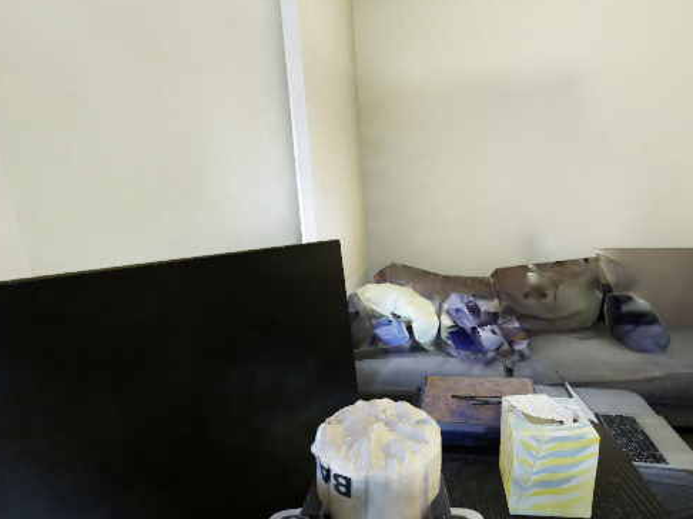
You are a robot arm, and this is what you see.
Measured only along the gripper's pointing direction, how far away from the fingertips is the tissue box at pixel column 538, row 434? In inches, please.
Answer:
14.2
What lateral offset do the fingertips have to make up to be aligned with the tissue box at pixel column 538, row 434? In inches, please. Use signs: + is right.
Answer:
7.8
